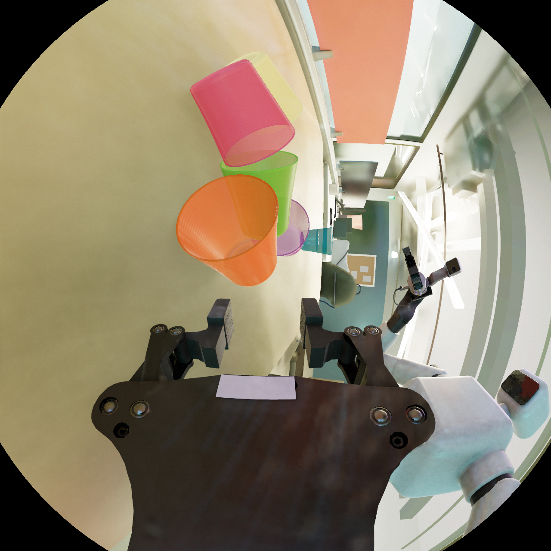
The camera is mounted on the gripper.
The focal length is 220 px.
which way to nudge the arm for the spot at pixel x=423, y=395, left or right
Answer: Right
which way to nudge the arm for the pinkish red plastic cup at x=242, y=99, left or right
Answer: Left
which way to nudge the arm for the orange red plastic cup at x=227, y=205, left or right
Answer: Left
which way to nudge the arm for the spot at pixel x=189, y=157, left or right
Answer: Left
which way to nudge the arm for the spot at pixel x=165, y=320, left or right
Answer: Left
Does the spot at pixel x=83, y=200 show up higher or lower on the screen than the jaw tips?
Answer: Higher
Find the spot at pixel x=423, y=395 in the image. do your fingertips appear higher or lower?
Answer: Higher
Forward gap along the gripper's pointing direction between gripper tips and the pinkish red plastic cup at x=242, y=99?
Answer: 7.3 centimeters
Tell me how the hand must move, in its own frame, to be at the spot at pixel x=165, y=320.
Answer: 7.4 centimeters to the left, 2.5 centimeters down, 3.0 centimeters forward
